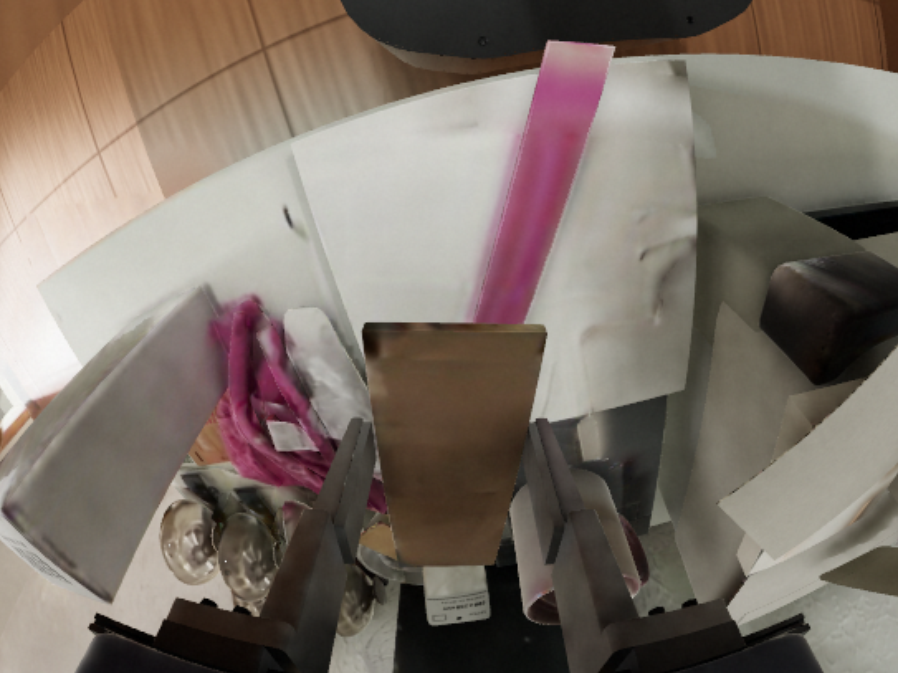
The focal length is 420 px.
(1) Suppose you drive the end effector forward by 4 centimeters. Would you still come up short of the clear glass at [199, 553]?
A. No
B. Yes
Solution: B
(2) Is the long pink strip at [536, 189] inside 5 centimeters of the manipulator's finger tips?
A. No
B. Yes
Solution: A
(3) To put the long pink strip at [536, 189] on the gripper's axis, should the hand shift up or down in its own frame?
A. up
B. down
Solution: A
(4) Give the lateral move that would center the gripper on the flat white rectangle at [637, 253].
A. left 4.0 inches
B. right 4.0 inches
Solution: B
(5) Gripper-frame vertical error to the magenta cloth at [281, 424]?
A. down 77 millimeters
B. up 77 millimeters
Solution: A
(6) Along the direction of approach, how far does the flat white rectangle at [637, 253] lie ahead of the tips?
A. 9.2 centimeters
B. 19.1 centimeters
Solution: A
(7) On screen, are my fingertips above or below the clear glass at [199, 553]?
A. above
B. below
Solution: A
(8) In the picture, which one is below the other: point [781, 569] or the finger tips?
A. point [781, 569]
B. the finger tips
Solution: A
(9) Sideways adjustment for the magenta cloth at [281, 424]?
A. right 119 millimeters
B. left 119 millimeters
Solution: B
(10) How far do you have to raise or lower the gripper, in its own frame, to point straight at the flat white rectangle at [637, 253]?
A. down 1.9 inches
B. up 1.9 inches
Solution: B
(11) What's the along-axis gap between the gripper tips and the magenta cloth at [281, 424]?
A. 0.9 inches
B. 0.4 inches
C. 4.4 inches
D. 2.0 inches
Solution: C
